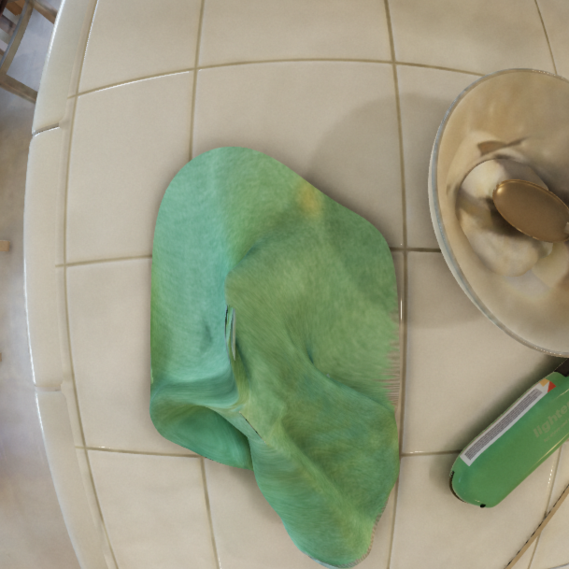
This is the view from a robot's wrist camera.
Q1. What's the range from the camera to the point at (17, 144)? (in inches) Tell me briefly.
A1. The point at (17, 144) is at a depth of 46.3 inches.

Q2. Quick one: the towel at (271, 293) or the point at (180, 135), which is farther out from the camera? Use a full sentence.
A2. Of the point at (180, 135) and the towel at (271, 293), the more remote from the camera is the point at (180, 135).

Q3. More than 3 inches between the camera and the green lighter at (535, 438)?
A3. yes

Q4. distance camera the spoon at (510, 198)
(in inches) Tell me briefly.
A4. The spoon at (510, 198) sits 6.8 inches from the camera.

Q5. Looking at this photo, is the point at (539, 74) farther from the camera than the point at (92, 169)?
A5. no

Q6. Quick sanity check: the point at (107, 248) more than 13 inches out from the camera?
A6. no

Q7. What's the camera depth reading for the point at (120, 70)? (in inches) Tell me briefly.
A7. The camera depth at the point at (120, 70) is 7.9 inches.

